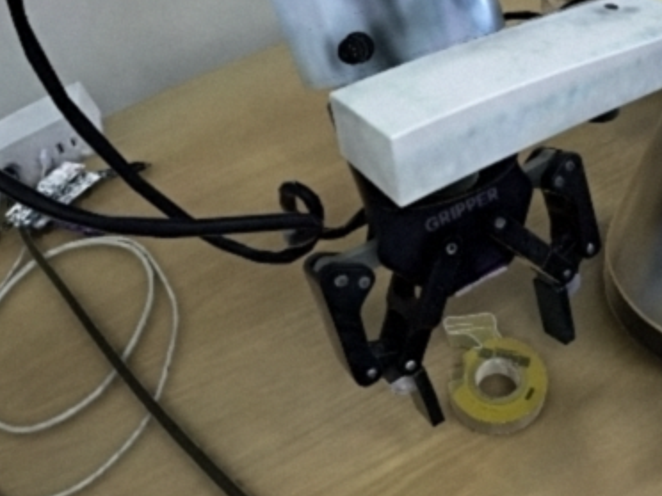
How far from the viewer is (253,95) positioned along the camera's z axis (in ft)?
1.969

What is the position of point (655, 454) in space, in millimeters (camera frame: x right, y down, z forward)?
(175, 114, 265)

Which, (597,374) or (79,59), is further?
(79,59)

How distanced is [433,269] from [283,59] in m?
0.474

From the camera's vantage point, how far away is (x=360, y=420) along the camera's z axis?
322mm

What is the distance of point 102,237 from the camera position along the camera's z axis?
18.94 inches

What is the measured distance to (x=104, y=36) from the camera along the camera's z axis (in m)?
0.670

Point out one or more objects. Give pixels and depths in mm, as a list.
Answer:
- yellow tape roll [524,360]: 309 mm
- dark cable [193,450]: 315 mm

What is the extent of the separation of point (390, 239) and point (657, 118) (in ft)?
1.200

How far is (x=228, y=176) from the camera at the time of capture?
19.96 inches

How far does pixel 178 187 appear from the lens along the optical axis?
512mm

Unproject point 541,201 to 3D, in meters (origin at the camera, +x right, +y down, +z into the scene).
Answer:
(0.158, -0.036, 0.412)

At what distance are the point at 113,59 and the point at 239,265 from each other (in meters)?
0.433

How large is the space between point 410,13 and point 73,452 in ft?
1.092

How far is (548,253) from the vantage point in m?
0.261

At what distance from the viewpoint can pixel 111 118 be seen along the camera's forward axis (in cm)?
63.9

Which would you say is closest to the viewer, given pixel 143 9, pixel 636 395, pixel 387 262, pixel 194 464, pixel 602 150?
pixel 387 262

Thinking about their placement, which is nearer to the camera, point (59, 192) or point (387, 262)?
point (387, 262)
